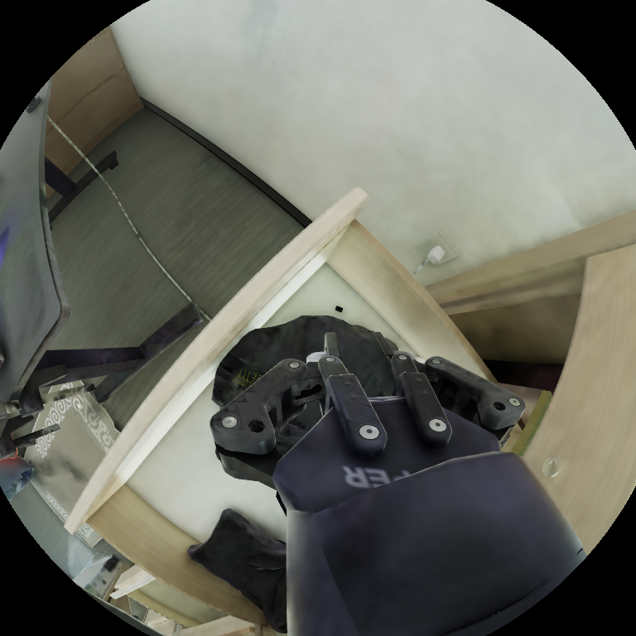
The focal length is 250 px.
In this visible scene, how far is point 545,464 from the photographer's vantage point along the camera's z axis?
104 mm

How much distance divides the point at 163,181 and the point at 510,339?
1.373 metres

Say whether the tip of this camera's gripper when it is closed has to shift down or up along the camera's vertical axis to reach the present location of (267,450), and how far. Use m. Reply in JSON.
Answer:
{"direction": "down", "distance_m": 0.026}

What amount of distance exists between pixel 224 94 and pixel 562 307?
0.983 m

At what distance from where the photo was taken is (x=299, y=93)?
38.3cm

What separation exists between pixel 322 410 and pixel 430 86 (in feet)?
1.427

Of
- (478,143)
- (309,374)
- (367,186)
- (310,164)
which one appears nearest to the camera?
(309,374)

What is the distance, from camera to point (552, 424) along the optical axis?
123mm

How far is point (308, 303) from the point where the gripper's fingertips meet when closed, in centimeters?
22.5

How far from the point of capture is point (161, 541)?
9.63 inches

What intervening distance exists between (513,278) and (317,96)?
1.673ft

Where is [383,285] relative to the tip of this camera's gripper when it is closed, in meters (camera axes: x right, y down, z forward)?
(0.062, -0.062, 0.148)

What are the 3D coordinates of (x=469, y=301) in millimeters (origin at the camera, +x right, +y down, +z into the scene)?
(313, -33, 448)

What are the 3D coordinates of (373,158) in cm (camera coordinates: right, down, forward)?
(11.8, -33.6, 43.9)

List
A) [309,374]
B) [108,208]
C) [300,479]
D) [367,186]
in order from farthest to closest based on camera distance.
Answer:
[108,208] > [367,186] > [309,374] > [300,479]

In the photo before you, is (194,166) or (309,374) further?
(194,166)

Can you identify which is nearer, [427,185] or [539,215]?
[539,215]

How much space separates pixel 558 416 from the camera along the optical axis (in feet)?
0.401

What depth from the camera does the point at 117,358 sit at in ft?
1.810

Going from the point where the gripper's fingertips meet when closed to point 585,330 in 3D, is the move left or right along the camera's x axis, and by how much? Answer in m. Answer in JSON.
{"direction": "right", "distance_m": 0.236}

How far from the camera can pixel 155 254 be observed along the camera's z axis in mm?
834

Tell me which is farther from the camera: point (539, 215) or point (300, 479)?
point (539, 215)

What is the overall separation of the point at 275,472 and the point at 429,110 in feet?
1.518

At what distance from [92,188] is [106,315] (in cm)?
71.4

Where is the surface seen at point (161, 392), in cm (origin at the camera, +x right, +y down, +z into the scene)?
(-13.5, 6.4, 17.8)

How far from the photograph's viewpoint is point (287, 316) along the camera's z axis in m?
0.380

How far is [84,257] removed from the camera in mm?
761
